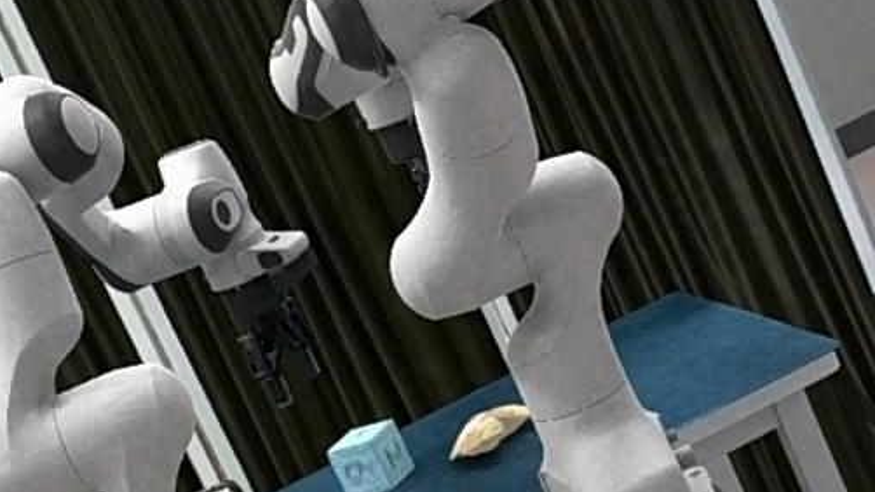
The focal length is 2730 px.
Give your best guess for how wide the light blue cube is.
A) 0.05 metres
B) 0.09 metres
C) 0.18 metres
D) 0.35 metres
B
